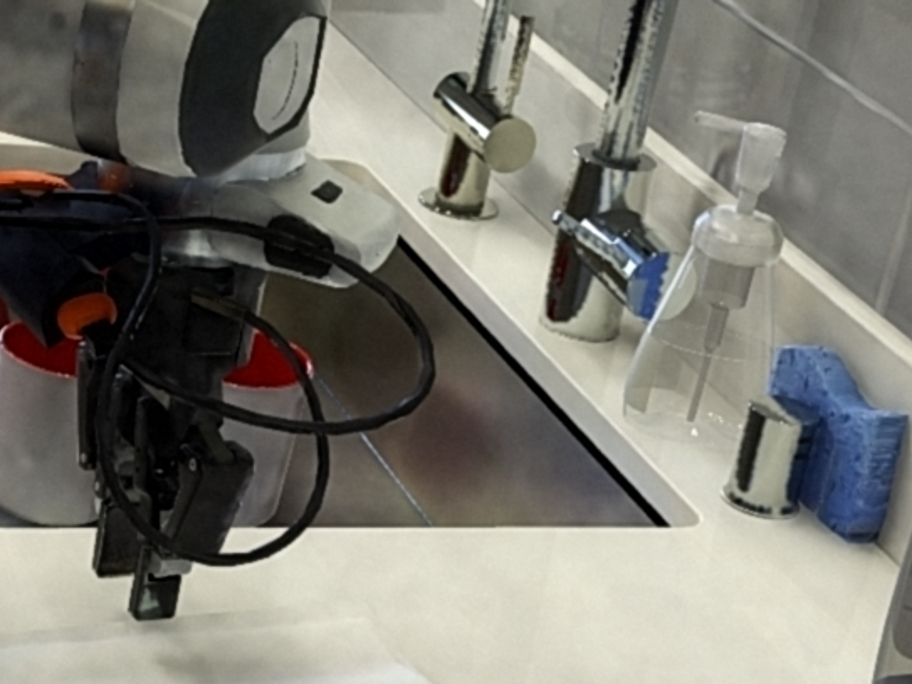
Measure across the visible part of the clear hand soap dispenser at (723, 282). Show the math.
Actual span ≈ 18.8 cm
Endpoints: (681, 443), (765, 124)
Span in pixels = √((765 - 681)² + (443 - 124)²) = 330 px
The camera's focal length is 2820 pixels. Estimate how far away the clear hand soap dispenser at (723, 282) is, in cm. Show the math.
Distance from the camera = focal length · actual span / span in pixels = 2820 · 18.8 / 330 = 160.7 cm
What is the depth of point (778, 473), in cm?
154.4
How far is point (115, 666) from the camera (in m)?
1.283
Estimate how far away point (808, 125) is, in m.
1.635
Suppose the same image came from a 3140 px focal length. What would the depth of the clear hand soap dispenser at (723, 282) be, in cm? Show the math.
Distance from the camera = focal length · actual span / span in pixels = 3140 · 18.8 / 330 = 178.9 cm
